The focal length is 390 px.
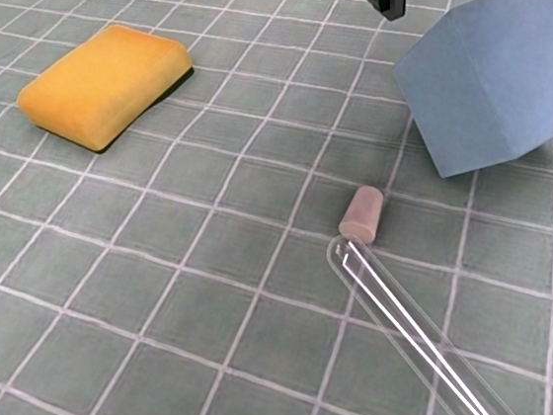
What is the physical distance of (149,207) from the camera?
25.7cm

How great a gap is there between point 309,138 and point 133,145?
0.382 feet

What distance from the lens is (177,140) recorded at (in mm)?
277

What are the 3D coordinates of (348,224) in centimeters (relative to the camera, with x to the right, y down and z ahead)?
(3.9, 0.9, 20.0)

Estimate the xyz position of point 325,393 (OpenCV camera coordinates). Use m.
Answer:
(0.024, 0.083, 0.178)

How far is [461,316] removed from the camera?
17.8 cm

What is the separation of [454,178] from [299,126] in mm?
107

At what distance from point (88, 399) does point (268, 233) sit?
11.1 cm

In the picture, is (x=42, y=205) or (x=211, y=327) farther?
(x=42, y=205)

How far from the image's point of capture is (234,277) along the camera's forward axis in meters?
0.218

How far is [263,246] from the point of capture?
0.735ft

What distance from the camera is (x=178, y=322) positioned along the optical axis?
0.213 metres

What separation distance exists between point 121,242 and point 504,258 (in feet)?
0.695

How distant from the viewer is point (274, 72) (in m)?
0.302

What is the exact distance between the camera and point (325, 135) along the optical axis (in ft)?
0.842
